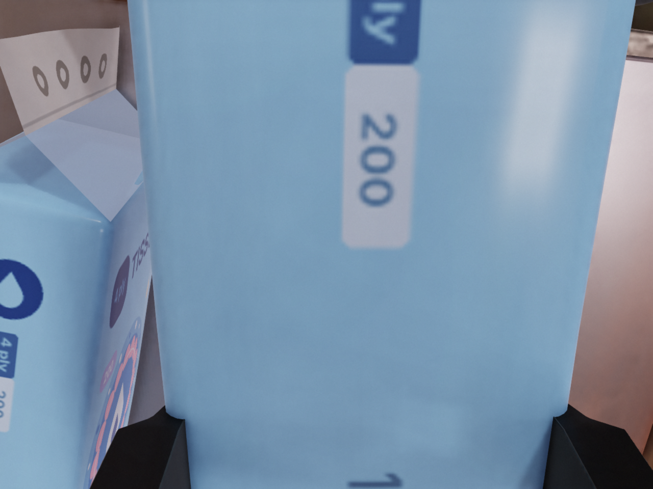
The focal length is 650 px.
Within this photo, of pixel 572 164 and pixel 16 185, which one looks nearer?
pixel 572 164

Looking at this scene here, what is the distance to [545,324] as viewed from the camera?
0.122 m

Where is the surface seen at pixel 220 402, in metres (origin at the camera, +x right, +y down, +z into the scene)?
(-0.021, 0.031, 0.127)

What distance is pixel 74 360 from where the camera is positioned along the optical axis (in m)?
0.311

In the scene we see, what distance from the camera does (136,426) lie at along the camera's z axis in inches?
4.98

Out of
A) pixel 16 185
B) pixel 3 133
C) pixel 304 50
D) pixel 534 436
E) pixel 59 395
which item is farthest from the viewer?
pixel 3 133

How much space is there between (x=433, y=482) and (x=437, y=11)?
9.1 cm

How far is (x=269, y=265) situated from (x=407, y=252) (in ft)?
0.082

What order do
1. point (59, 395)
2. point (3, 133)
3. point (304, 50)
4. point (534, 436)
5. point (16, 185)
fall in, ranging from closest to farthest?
point (304, 50)
point (534, 436)
point (16, 185)
point (59, 395)
point (3, 133)

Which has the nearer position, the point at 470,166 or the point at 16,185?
the point at 470,166

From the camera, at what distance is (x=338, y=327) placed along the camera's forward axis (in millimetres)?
121

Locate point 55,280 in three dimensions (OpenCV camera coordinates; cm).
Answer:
(-12.3, 1.7, 29.6)

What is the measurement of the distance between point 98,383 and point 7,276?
0.074 metres

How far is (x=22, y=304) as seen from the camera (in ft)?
0.981

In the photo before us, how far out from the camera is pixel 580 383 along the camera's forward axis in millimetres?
524

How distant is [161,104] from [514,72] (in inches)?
2.28

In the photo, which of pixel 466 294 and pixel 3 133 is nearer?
pixel 466 294

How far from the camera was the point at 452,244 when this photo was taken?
0.116 meters

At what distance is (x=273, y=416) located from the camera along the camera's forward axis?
0.420ft

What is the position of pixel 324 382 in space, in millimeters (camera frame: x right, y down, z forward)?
(0, 27, 125)

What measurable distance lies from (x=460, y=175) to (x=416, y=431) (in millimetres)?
52

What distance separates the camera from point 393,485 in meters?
0.134
